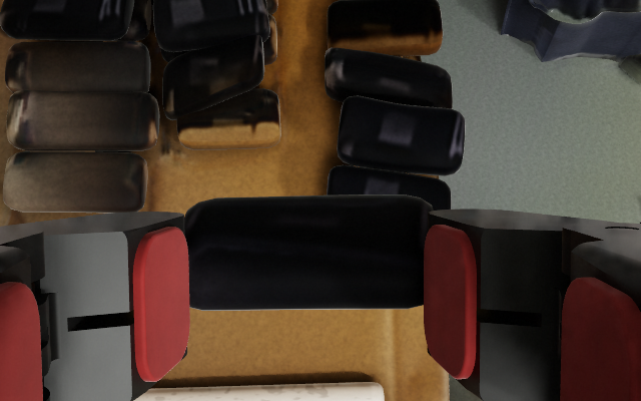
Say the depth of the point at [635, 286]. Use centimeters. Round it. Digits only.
8
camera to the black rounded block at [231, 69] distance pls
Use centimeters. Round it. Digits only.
40
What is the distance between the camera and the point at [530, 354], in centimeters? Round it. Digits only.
14
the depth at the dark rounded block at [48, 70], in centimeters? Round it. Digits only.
41
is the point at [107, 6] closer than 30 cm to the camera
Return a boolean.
false
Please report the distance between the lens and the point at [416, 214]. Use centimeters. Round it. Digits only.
19
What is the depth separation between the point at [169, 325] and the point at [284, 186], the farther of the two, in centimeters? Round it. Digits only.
26
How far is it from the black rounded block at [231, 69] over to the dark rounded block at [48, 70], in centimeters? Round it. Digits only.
12
